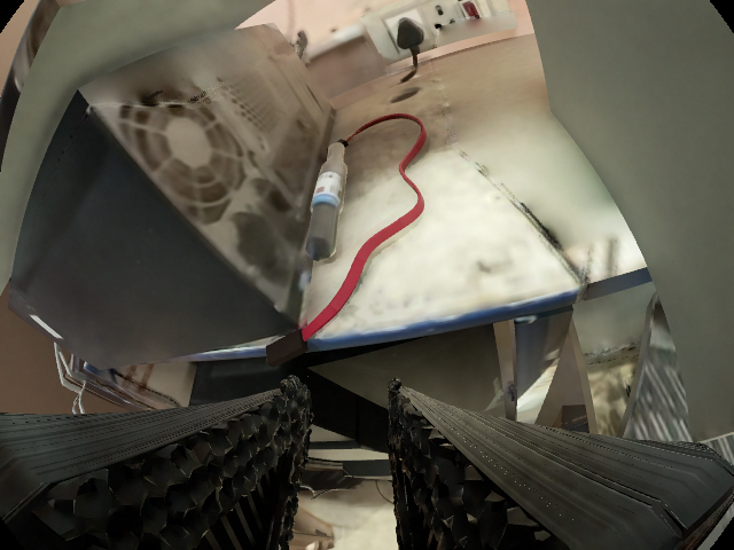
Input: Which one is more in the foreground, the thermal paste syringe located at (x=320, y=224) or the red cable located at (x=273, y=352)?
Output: red cable
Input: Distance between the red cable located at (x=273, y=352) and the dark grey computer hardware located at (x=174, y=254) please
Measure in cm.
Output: 8.1
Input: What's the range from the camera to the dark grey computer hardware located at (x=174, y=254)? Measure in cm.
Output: 13.0
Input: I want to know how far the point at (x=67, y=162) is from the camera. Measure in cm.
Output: 8.3
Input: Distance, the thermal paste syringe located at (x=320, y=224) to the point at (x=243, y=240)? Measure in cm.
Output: 6.2
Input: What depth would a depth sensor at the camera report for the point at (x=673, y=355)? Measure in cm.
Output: 11.3
